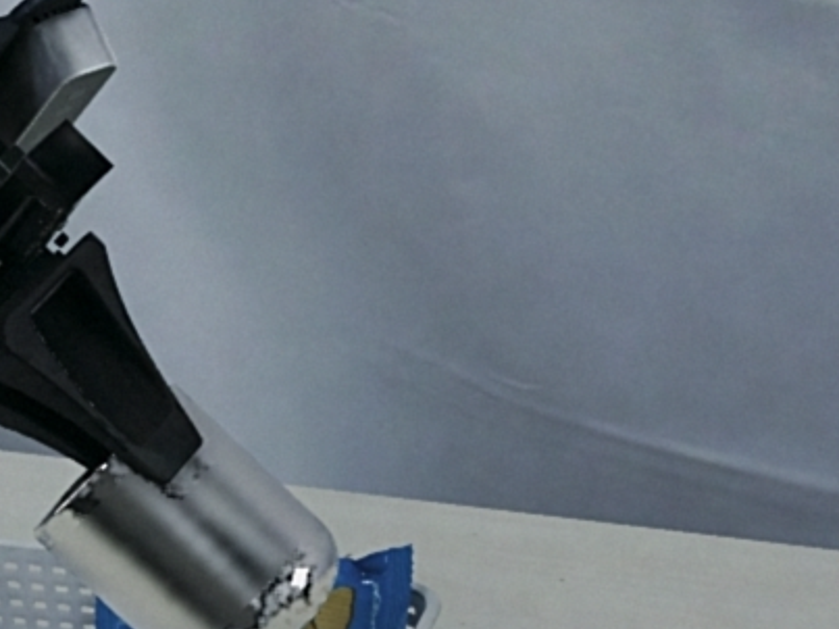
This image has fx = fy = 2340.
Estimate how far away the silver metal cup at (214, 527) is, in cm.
74.2
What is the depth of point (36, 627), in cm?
91.1
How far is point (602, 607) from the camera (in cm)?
102.2
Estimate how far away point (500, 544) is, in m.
1.079
